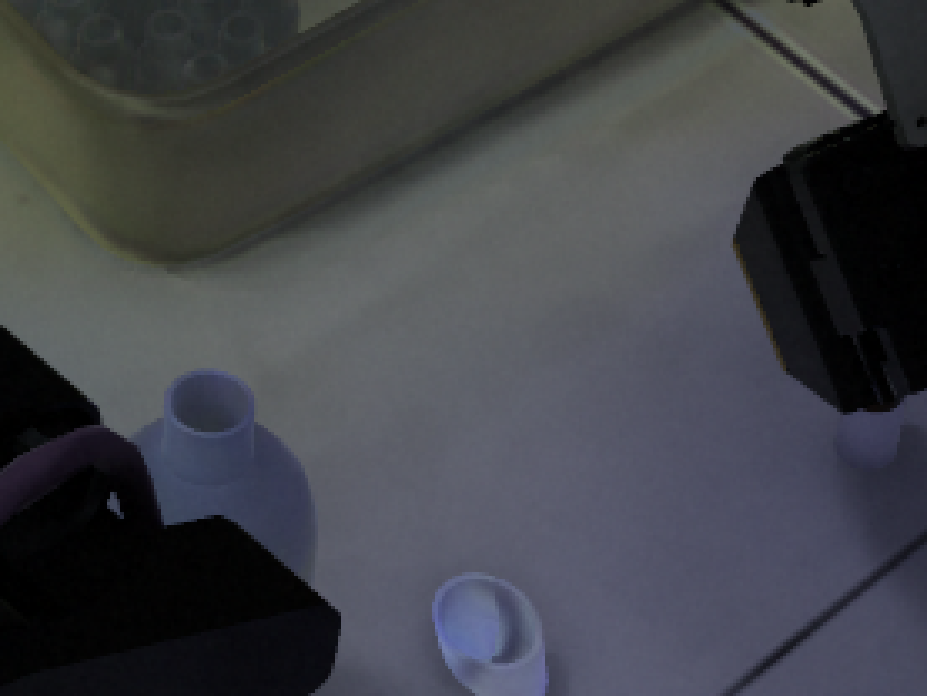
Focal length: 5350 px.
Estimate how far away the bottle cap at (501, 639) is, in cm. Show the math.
Physical span: about 2.5 cm
Endpoints: (442, 648), (541, 634)
Apparent span = sqrt((541 - 442)^2 + (648 - 634)^2) = 100 px
Depth = focal length * physical span / apparent span = 5350 * 2.5 / 100 = 133.8 cm
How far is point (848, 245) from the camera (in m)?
1.222
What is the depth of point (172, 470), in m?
1.203
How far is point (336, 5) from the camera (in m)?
1.450
